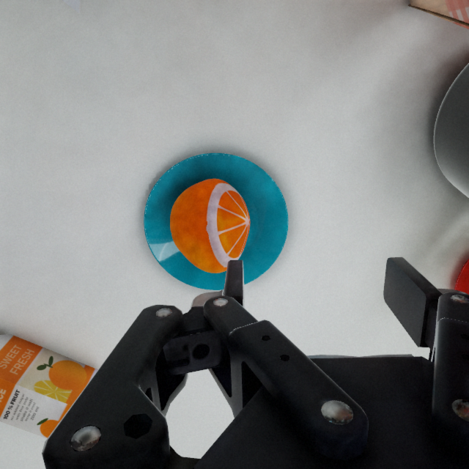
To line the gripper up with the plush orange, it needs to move five centimetres to the left.
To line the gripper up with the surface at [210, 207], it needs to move five centimetres to the left.
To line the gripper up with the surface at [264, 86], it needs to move two centimetres to the left.
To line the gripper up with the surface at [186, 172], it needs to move seven centimetres to the left.
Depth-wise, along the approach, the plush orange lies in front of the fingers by four centimetres.
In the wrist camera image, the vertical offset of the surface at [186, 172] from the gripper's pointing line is three centimetres up.
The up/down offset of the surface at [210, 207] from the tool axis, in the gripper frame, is two centimetres up.
